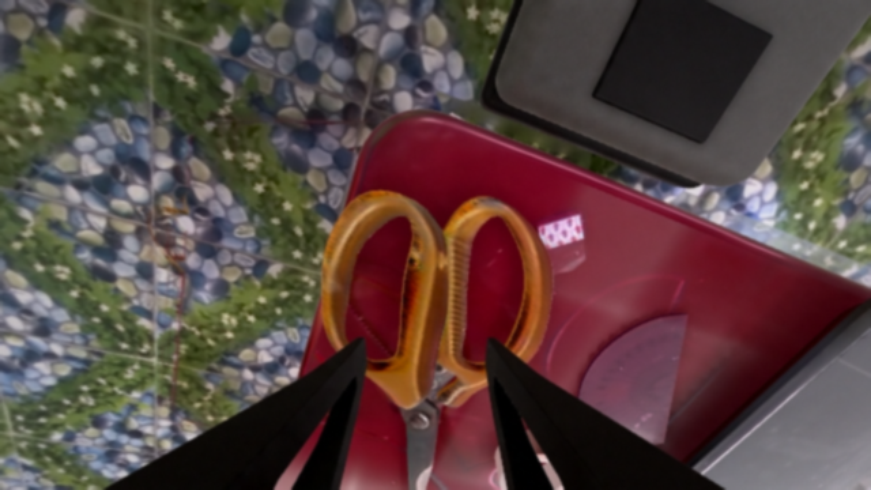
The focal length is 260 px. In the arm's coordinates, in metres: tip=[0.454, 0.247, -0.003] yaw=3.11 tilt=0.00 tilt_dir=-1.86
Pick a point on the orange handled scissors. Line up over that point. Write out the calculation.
Orange handled scissors: pixel (441, 297)
Spot straight below the gripper: (427, 326)
Error right in the image ≈ 0.007 m
Error up in the image ≈ 0.015 m
Image right, in the arm's axes = (cos(yaw), sin(yaw)) = (cos(3.11), sin(3.11)) = (-1.000, 0.032)
Image up, in the arm's axes = (-sin(yaw), cos(yaw)) = (-0.032, -1.000)
Move = error right * image right + error up * image up = 0.007 * (-1.000, 0.032) + 0.015 * (-0.032, -1.000) = (-0.007, -0.015) m
Target = tip + move = (0.454, 0.247) + (-0.007, -0.015) = (0.447, 0.232) m
Length of the move = sqrt((-0.007)^2 + (-0.015)^2) = 0.017 m
Lined up already (within 0.02 m)? 0.017 < 0.02, so yes
